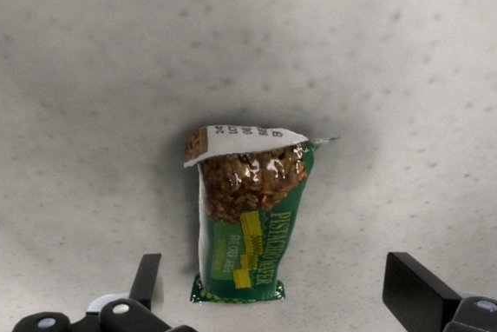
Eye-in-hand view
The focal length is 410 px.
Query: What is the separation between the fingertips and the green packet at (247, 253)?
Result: About 1.7 centimetres from the green packet at (247, 253).
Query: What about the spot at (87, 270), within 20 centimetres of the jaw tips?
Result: yes
